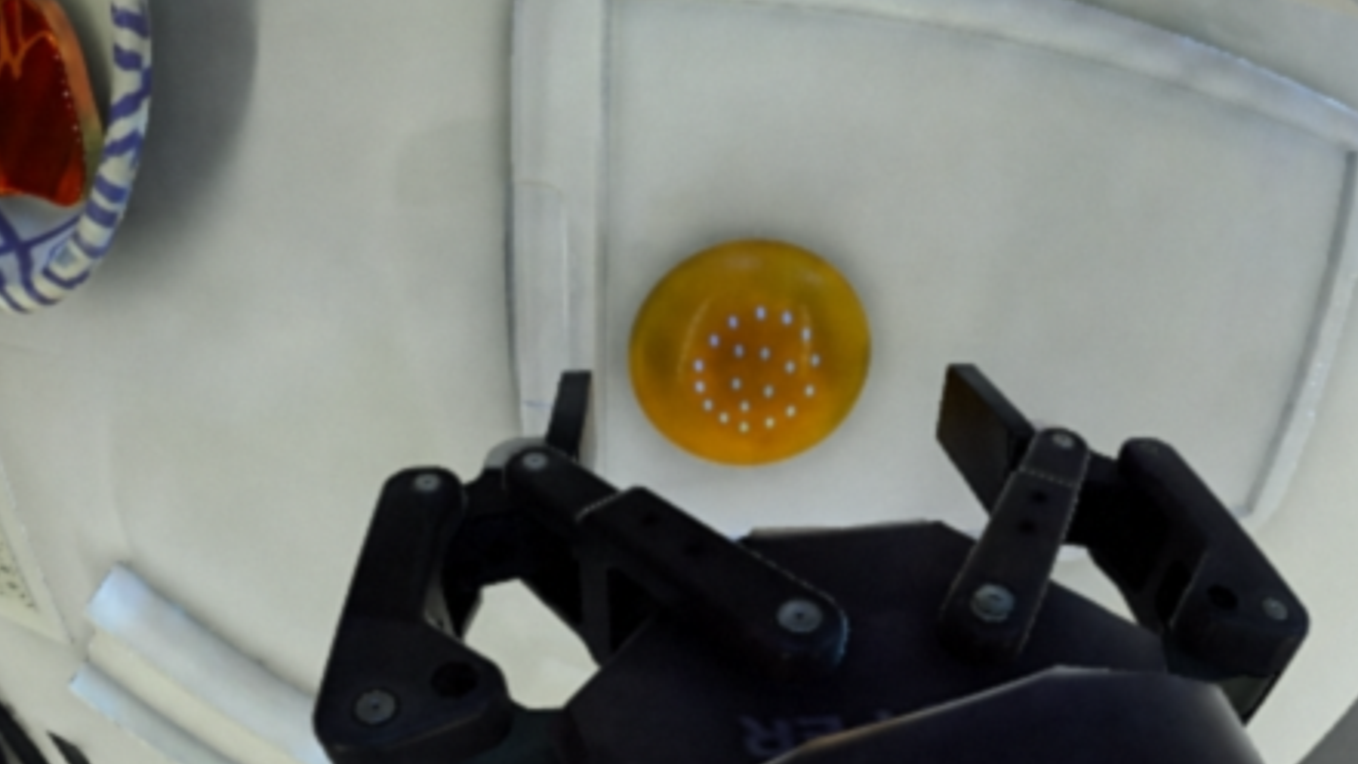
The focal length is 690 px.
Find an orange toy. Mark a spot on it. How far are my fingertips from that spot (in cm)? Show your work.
Where the fingertips would meet: at (766, 379), depth: about 17.6 cm
Orange toy: at (755, 377), depth: about 18.5 cm
Forward = object depth - fingertip depth = 18.5 - 17.6 = 0.9 cm
Right of the fingertips: about -0.1 cm
Down from the fingertips: about 0.0 cm
Straight-line distance = sqrt(forward^2 + right^2 + down^2) = sqrt(0.9^2 + (-0.1)^2 + 0.0^2) = 0.9 cm
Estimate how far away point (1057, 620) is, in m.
0.080
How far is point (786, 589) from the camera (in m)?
0.081
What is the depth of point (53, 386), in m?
0.208
